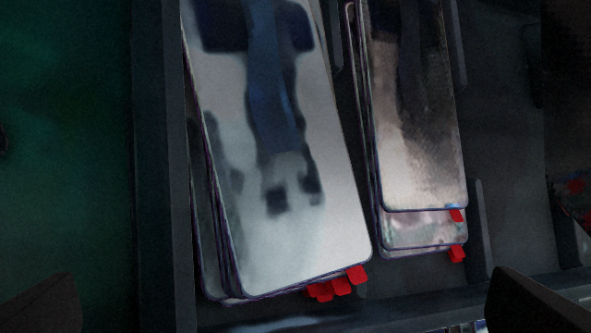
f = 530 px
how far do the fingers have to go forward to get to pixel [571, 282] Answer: 19.3 centimetres.
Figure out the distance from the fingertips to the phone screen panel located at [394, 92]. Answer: 23.2 centimetres.
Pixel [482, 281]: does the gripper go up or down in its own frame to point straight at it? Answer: Down.
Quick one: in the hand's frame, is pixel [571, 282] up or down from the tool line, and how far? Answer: Down: 17.0 centimetres.
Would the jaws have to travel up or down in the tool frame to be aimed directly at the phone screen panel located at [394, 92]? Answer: Down.
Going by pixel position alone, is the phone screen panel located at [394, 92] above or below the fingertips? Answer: Above.
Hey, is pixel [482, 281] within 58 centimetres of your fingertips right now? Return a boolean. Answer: True
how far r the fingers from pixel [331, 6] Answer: 22.5 centimetres.
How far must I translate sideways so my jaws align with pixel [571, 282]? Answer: Right: 19.8 centimetres.
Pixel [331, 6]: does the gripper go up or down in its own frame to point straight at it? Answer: Up.
